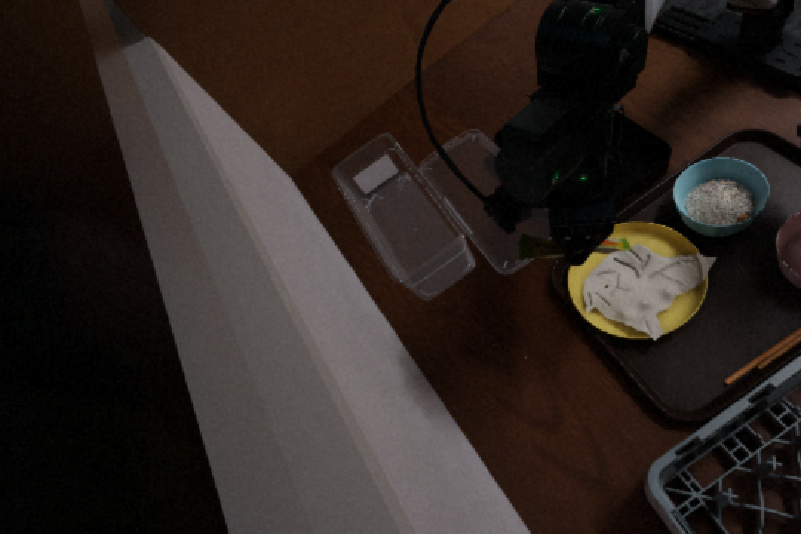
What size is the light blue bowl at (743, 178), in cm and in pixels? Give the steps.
Real span ≈ 12.1 cm
Edge pixels: (688, 226), (750, 163)
Span in the image = √((750 − 688)² + (226 − 163)²) = 88 px
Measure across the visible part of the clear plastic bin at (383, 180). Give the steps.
Real span ≈ 13.4 cm
Edge pixels: (369, 242), (437, 194)
Span in the image = √((437 − 369)² + (242 − 194)²) = 83 px
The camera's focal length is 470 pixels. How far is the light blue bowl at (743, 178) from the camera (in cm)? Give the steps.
Depth = focal length × real span ÷ span in the image = 470 × 12.1 ÷ 88 = 64.6 cm
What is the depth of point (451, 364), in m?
0.717
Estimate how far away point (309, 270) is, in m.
0.554
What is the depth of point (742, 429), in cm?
55.6
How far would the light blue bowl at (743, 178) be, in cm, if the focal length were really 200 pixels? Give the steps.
Depth = focal length × real span ÷ span in the image = 200 × 12.1 ÷ 88 = 27.5 cm
